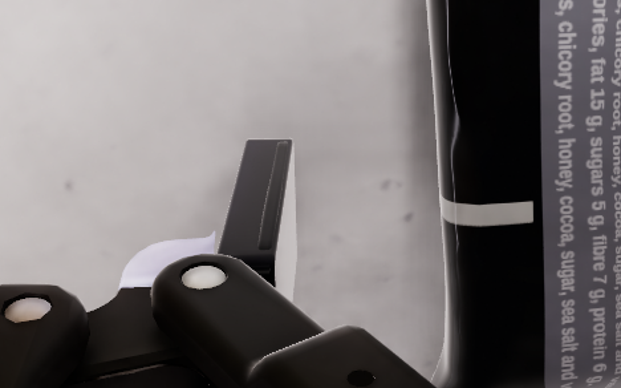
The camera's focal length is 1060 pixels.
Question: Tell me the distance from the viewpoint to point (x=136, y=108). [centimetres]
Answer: ~19 cm

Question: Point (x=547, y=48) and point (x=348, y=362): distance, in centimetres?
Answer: ~8 cm

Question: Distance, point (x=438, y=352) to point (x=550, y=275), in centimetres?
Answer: ~4 cm

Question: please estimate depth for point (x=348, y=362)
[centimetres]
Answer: ~10 cm

